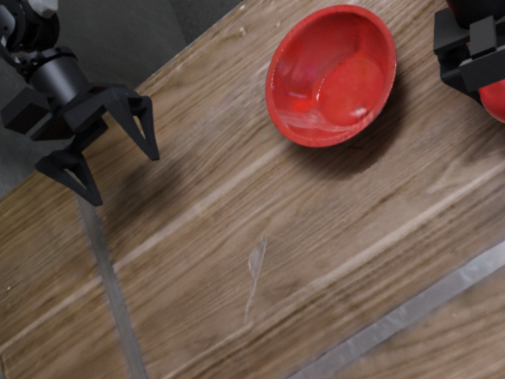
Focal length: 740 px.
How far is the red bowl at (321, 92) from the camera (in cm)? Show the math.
Real size ≈ 16.5 cm
Edges: (297, 143), (365, 7)
Apparent size = sqrt((365 - 297)^2 + (143 - 7)^2) = 152 px
Distance from the camera = focal length * real size / apparent size = 740 * 16.5 / 152 = 80.3 cm
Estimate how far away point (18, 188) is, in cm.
109.1
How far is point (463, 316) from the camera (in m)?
0.730
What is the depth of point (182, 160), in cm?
94.9
